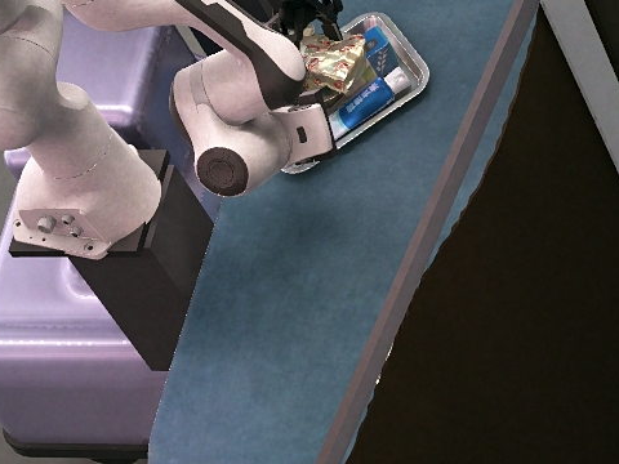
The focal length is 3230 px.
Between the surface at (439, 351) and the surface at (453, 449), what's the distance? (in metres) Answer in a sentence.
Between the surface at (439, 351) and the surface at (453, 449), the distance is 0.12 metres.
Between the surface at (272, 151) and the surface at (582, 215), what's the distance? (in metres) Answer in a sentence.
Between the surface at (272, 151) and the surface at (582, 215), the distance is 0.96 metres.
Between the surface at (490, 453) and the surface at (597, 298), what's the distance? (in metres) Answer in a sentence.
Between the surface at (490, 453) and the surface at (597, 298), the distance is 0.22 metres.
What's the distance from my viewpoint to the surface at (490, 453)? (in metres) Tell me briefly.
The surface at (490, 453) is at a depth of 3.20 metres.
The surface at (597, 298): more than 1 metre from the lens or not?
Yes.
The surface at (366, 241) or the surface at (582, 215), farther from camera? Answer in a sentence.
Of the surface at (366, 241) and the surface at (582, 215), the one with the larger depth is the surface at (366, 241).
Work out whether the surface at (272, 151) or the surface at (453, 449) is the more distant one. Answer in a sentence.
Between the surface at (272, 151) and the surface at (453, 449), the one lying at greater depth is the surface at (272, 151).
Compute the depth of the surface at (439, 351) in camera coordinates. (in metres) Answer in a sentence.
The photo places the surface at (439, 351) at a depth of 3.05 metres.
